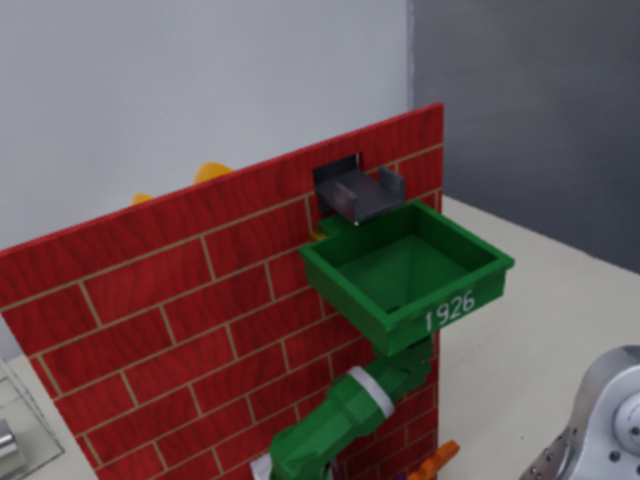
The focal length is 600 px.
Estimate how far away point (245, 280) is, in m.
0.27
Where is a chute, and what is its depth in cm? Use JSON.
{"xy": [344, 192], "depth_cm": 24.5}
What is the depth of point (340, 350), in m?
0.33
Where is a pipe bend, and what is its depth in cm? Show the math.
Position in the image: (297, 445)
Edges: (276, 478), (378, 384)
Span in the image = √((378 - 276)² + (478 - 384)²) = 139 px
True span ≈ 6.4 cm
Depth = focal length · true span / span in the image = 600 · 6.4 / 139 = 27.6 cm
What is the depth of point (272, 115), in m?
0.84
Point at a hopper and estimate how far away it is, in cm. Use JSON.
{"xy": [395, 294], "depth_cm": 28.5}
